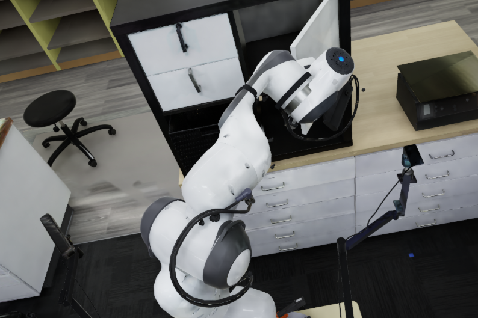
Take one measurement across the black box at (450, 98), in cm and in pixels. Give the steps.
Real size: about 31.7 cm
Opposite edges: (442, 55), (455, 123)
Size in pixels = sqrt((455 - 442)^2 + (123 - 55)^2) = 69 px
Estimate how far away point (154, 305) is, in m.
2.360
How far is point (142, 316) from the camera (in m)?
2.328
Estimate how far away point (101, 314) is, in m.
2.382
